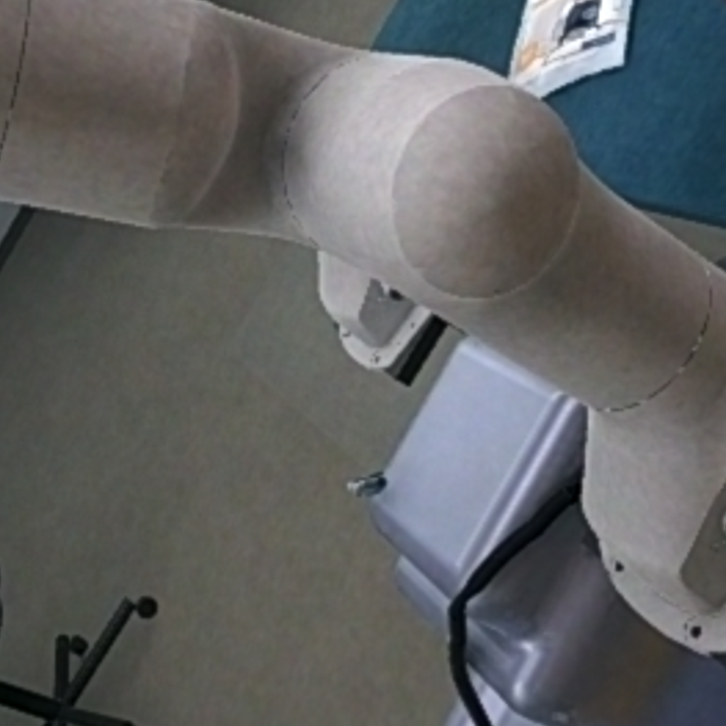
Between the point at (147, 216) and the point at (572, 277), what's the distance, in cm?
20.9 cm
I'd like to know which is nearer the camera: the point at (40, 73) or the point at (691, 594).
the point at (40, 73)
Is the point at (498, 465) nearer the camera than the point at (89, 175), or is it the reverse?
the point at (89, 175)
Tell me how far into the scene the point at (224, 97) sits, measured from the camera. Report lengths in cm.
49.3 cm
Give me the range from the camera to the point at (147, 216). Report lengths in cm.
50.5 cm
depth from camera for the point at (572, 277)
Report lengths in cm.
55.9 cm
Distance, the point at (498, 465) to the point at (224, 97), in cm?
49.2 cm
